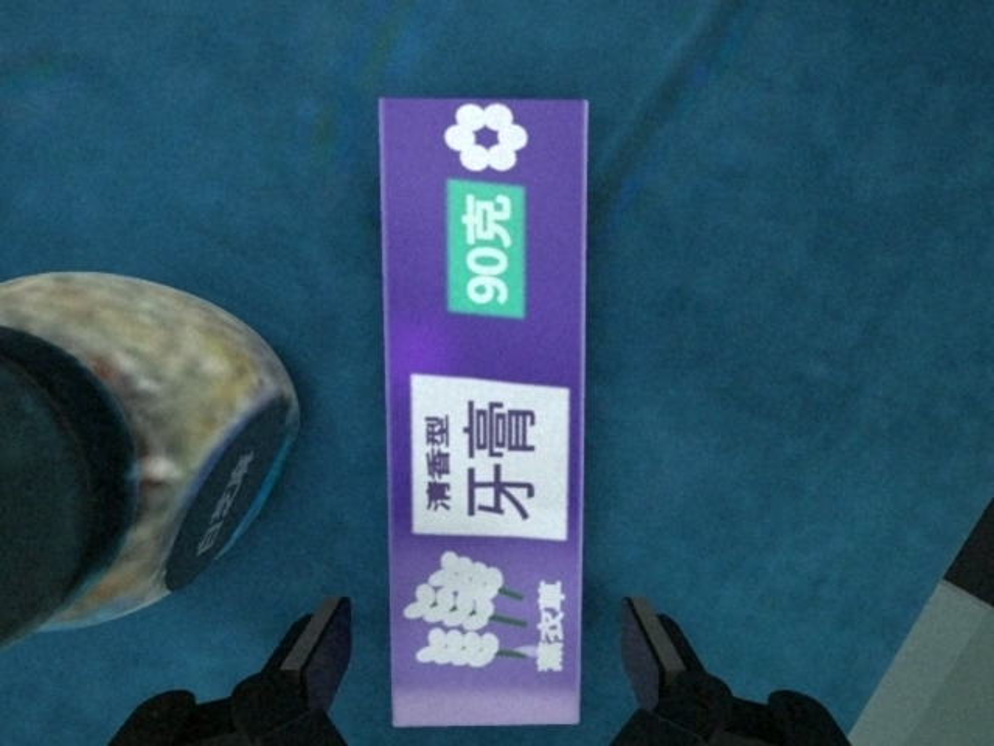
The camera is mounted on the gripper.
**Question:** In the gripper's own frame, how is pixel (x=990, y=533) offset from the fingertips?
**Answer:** right 283 mm, down 24 mm, forward 121 mm

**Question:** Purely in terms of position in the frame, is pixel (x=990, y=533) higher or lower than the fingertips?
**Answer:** higher

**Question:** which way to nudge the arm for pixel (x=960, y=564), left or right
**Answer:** right

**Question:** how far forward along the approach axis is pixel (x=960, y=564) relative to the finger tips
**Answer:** 124 mm

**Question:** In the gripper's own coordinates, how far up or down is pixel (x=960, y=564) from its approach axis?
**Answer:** down 43 mm

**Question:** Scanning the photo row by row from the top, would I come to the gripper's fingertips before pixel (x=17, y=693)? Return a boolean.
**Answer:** true

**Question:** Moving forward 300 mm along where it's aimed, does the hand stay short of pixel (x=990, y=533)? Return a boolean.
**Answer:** false

